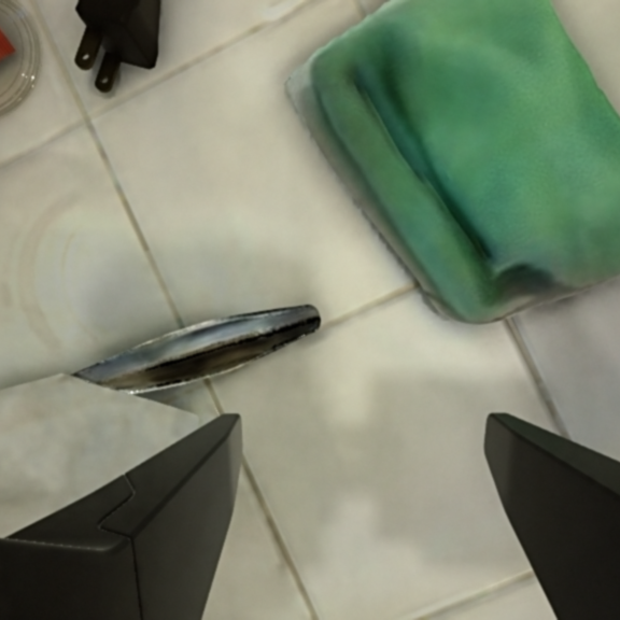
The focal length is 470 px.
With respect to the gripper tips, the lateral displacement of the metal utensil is 5.3 cm left.
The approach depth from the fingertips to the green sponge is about 6.8 cm.
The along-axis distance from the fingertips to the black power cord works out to 8.5 cm.
